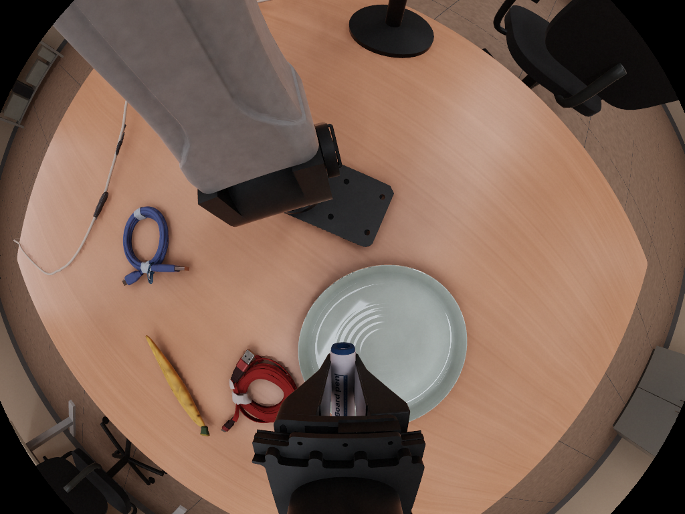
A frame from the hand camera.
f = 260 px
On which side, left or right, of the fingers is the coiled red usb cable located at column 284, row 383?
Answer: left
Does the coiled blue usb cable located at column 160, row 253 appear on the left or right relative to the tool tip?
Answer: left
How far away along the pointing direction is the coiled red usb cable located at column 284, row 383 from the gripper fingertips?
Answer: 6.6 centimeters
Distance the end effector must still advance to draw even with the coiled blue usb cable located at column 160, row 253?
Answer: 6.9 centimeters
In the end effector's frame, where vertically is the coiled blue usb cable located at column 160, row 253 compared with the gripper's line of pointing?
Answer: 8.1 centimeters up
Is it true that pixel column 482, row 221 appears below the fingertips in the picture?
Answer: no
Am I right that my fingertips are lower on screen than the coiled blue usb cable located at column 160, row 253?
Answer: yes
